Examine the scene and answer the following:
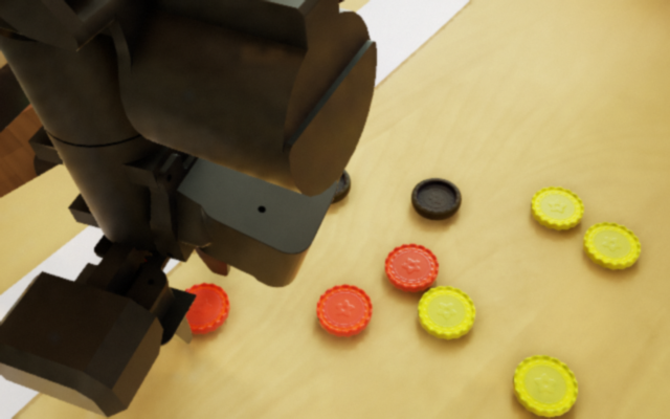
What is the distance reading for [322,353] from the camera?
35.7cm

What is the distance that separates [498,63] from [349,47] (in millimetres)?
345

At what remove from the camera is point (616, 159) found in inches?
17.19

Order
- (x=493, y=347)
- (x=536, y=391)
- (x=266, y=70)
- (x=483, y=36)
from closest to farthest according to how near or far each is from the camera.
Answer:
1. (x=266, y=70)
2. (x=536, y=391)
3. (x=493, y=347)
4. (x=483, y=36)

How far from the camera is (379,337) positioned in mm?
361

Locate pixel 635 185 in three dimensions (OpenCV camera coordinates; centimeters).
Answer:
(19.6, -1.5, 42.1)

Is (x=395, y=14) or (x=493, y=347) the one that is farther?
(x=395, y=14)

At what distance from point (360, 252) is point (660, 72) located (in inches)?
11.05

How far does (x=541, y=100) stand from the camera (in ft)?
1.574

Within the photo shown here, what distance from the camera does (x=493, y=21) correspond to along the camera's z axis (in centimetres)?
54.7

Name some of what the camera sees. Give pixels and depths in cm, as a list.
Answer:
- red disc [405, 265]: 38.5 cm
- yellow disc [552, 386]: 33.2 cm

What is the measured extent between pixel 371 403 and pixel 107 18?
0.236 m

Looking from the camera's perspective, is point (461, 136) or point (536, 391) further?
point (461, 136)

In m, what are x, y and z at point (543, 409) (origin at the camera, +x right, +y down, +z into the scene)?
(0.105, 0.100, 0.324)

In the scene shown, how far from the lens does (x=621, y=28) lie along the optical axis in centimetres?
52.9

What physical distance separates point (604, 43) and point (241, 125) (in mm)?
430

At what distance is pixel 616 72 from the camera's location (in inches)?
19.46

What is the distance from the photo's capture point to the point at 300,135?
18.0cm
